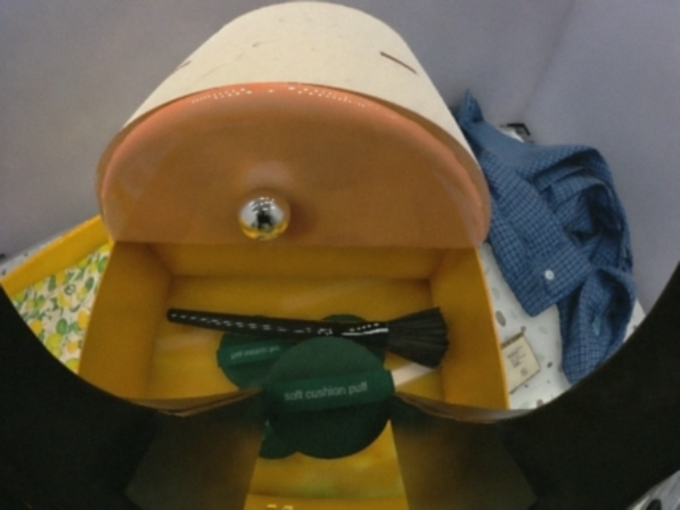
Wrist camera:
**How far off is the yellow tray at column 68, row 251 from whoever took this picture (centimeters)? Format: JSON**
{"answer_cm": 28.3}

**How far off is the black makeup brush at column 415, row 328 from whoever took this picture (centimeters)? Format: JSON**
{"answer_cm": 17.9}

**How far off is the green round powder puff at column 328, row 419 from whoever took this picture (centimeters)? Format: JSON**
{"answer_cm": 10.6}

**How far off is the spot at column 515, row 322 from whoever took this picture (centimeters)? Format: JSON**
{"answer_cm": 31.2}

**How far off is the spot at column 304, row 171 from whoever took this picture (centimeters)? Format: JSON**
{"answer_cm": 10.7}

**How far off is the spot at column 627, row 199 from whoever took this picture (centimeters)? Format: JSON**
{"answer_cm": 35.3}

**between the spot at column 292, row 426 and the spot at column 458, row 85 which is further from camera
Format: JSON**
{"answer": "spot at column 458, row 85"}

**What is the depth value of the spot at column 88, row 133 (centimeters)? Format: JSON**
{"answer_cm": 28.0}

